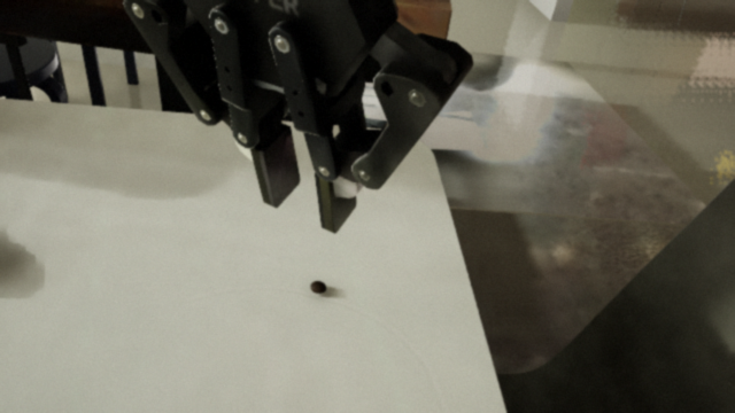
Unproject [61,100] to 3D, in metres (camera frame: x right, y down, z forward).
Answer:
(-0.706, -0.245, 1.246)

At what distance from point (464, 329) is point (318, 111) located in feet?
0.50

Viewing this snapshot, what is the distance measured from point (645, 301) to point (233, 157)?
40.0cm

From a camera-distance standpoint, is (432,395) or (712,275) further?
(712,275)

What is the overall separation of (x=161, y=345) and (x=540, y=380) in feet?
1.62

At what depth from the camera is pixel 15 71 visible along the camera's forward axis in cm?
79.2

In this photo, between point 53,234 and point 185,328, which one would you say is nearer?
point 185,328

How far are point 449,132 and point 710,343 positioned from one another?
1808 millimetres

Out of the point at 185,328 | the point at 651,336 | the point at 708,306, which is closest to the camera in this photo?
the point at 185,328

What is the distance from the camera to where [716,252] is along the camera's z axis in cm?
45.4

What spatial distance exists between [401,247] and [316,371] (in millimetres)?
108

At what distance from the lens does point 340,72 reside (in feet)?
0.59

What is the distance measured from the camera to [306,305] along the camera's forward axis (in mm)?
288

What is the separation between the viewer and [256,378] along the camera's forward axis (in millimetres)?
247

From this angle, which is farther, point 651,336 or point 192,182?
point 651,336

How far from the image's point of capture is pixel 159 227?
327 mm

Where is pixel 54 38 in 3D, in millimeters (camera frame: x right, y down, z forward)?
(-350, -188, 603)

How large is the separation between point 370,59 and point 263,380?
1.381ft

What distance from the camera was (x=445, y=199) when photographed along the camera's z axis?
0.39m

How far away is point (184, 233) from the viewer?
1.067ft

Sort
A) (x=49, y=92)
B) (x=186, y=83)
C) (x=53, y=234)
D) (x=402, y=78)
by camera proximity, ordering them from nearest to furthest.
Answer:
(x=402, y=78)
(x=186, y=83)
(x=53, y=234)
(x=49, y=92)

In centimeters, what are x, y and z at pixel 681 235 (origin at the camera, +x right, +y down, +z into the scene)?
(28.7, 2.7, 49.4)

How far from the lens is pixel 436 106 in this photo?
0.540ft
